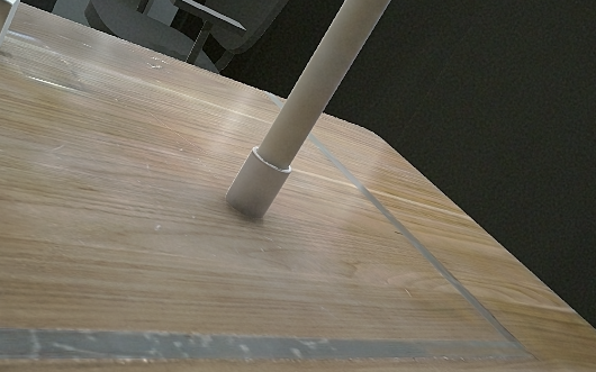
far object the surface at column 554, row 301 vs the surface at column 155, row 266	surface at column 554, row 301
distance between the surface at column 123, row 351 and the white pipe at column 361, row 15 (centimeters)	28
the surface at column 554, row 301 / the surface at column 100, row 233 distance (centimeters)	56
the white pipe at column 361, row 15 distance from viewpoint (centimeters)	48
more distant of the surface at column 123, row 351 / the surface at column 100, row 233	surface at column 100, row 233
the surface at column 170, row 188 z distance from camera (centimeters)	49
the surface at column 25, row 154 z distance from camera (centimeters)	42
the surface at column 106, row 163 camera range (centimeters)	47
